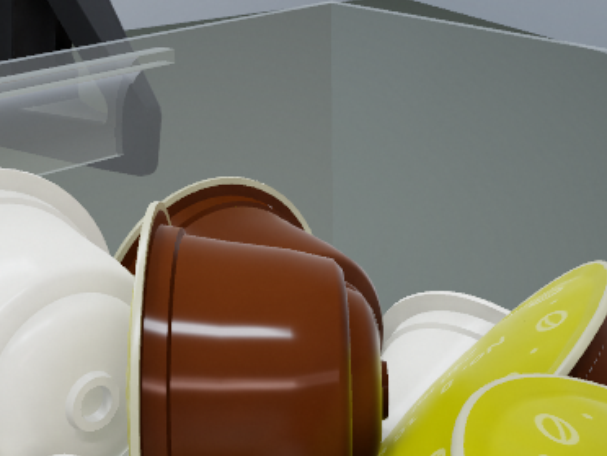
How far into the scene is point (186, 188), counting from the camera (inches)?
About 8.6 inches

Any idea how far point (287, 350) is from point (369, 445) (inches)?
About 0.7 inches

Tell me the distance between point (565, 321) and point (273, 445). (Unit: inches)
About 1.6 inches

